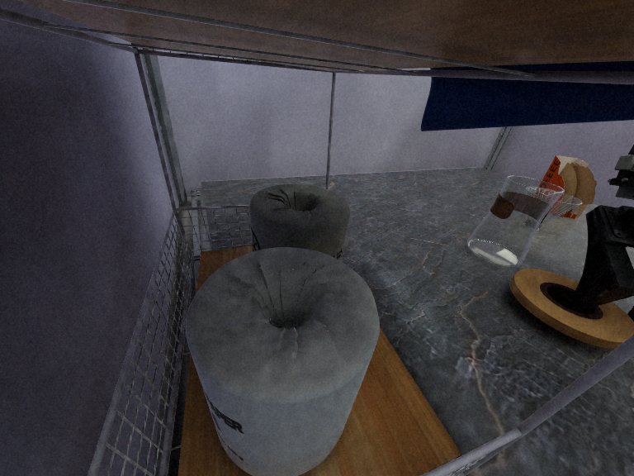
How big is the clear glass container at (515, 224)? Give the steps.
Physical size ≈ 15.3 cm
Edge pixels: (488, 261), (537, 179)
Size in the image = sqrt((537 - 488)^2 + (261 - 179)^2) = 96 px
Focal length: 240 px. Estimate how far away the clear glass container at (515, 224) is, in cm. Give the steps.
Depth = focal length * physical size / size in the image = 240 * 15.3 / 96 = 38.2 cm
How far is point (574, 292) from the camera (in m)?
0.32
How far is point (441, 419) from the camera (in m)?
0.20
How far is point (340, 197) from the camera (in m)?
0.27
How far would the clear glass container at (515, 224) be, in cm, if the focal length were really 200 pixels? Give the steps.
Depth = focal length * physical size / size in the image = 200 * 15.3 / 96 = 31.9 cm
